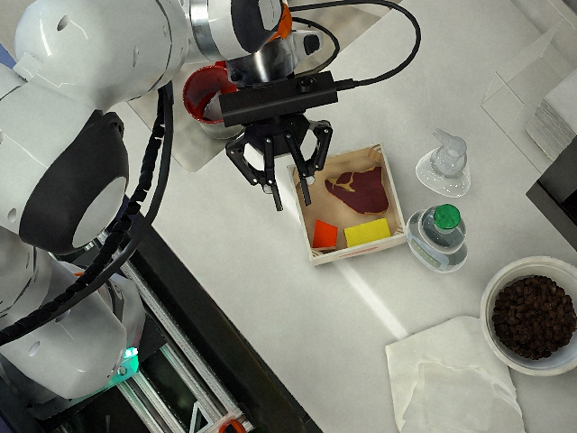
Q1. Could you estimate how far the coffee beans at 505,328 is from the camera?
A1. Roughly 1.40 metres

Q2. Could you estimate how far the point at 263,106 is from the camera?
A2. Roughly 1.19 metres

Q3. Could you estimate how far the point at 478,188 is from the camera?
A3. Roughly 1.46 metres

Q4. Could you estimate how far the point at 54,142 is from the camera?
A4. Roughly 0.80 metres

